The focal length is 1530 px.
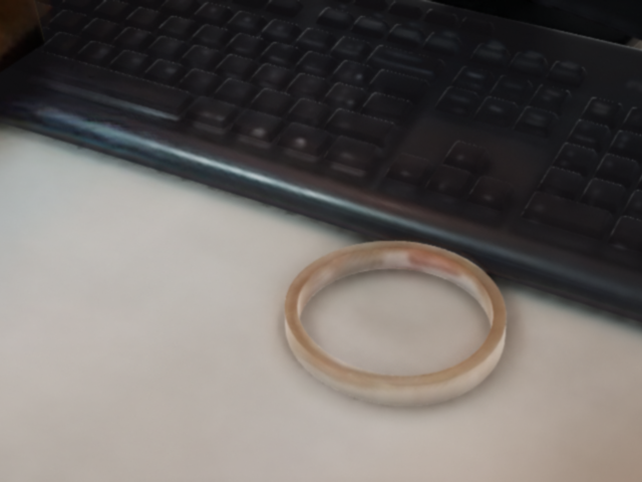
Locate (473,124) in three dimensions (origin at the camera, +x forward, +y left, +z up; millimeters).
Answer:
(696, -70, 53)

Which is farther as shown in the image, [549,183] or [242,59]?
[242,59]

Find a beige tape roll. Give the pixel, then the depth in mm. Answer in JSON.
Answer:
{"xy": [383, 259], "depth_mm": 639}

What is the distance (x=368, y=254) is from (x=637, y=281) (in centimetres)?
11.1

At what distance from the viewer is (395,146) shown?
0.686m

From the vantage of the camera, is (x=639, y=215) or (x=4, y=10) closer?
(x=639, y=215)

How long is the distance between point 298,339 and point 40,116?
0.197 meters

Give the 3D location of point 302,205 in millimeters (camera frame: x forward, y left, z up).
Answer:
(666, 8, 16)

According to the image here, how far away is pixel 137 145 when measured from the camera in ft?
2.287

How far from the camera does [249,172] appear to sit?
2.225 ft

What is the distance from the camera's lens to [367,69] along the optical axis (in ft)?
2.376

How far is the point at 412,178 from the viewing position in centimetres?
66.4

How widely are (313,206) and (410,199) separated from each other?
0.139 feet

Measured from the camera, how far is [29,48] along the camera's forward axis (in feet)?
2.418

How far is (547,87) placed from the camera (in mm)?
707

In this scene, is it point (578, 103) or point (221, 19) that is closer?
point (578, 103)

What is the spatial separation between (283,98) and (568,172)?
0.139 m

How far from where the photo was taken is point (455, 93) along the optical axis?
2.320 feet
